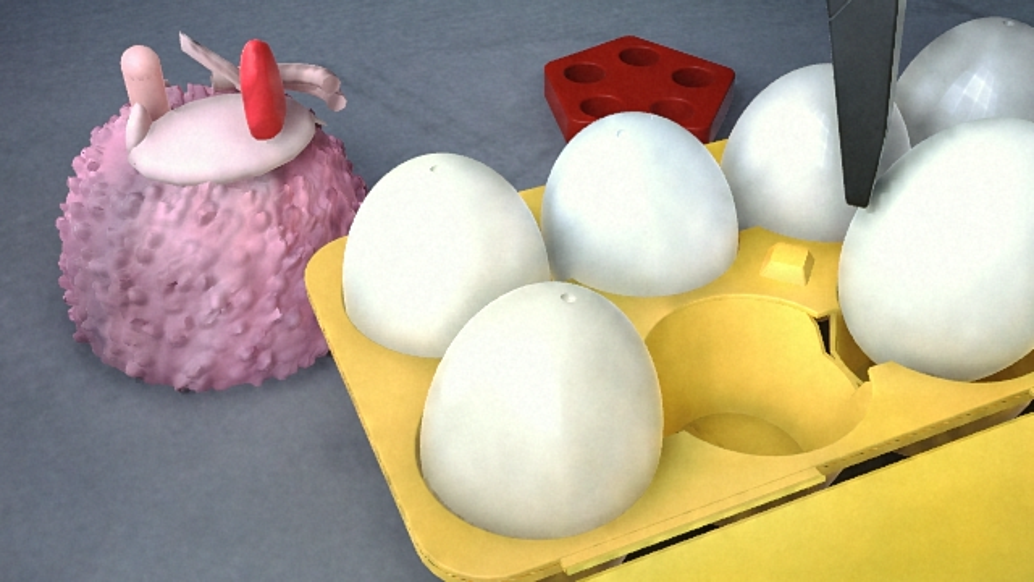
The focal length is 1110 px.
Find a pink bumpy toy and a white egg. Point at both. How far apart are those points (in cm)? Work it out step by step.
Pink bumpy toy: at (189, 222), depth ≈ 22.3 cm
White egg: at (635, 186), depth ≈ 20.7 cm
Difference across the image ≈ 8.8 cm
Depth difference = 22.3 − 20.7 = 1.6 cm
Straight-line distance = √(difference across the image² + depth difference²) = √(8.8² + 1.6²) = 8.9 cm
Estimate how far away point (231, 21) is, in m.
0.370
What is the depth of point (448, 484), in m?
0.177
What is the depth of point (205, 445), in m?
0.227
